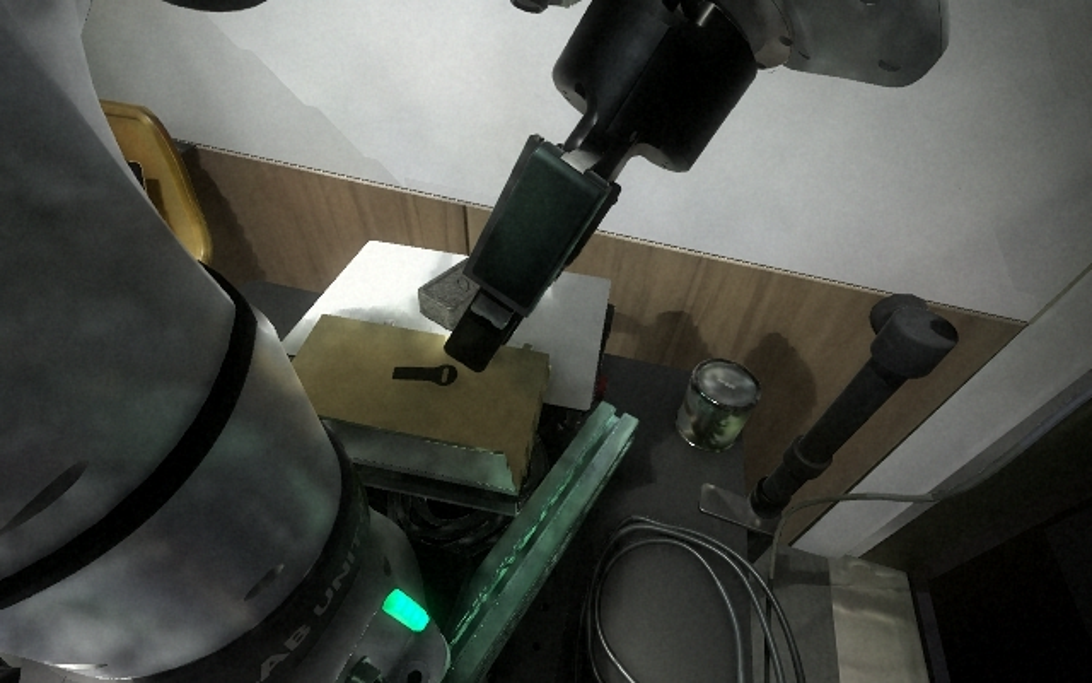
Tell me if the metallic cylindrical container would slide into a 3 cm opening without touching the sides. no
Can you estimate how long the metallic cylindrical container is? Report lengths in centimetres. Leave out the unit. 9.0
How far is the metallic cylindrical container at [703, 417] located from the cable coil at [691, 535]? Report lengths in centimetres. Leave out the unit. 10.3
